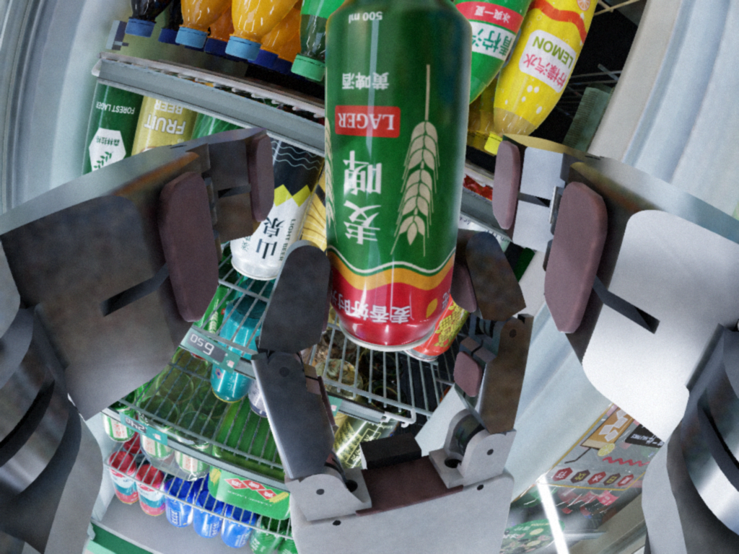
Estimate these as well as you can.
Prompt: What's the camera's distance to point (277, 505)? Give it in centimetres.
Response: 52 centimetres

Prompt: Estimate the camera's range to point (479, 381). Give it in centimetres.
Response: 20 centimetres

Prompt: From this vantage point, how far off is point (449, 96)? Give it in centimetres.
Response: 13 centimetres

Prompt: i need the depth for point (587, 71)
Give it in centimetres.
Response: 65 centimetres

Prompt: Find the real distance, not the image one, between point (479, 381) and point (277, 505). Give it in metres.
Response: 0.50 metres

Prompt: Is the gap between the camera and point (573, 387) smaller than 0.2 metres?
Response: no

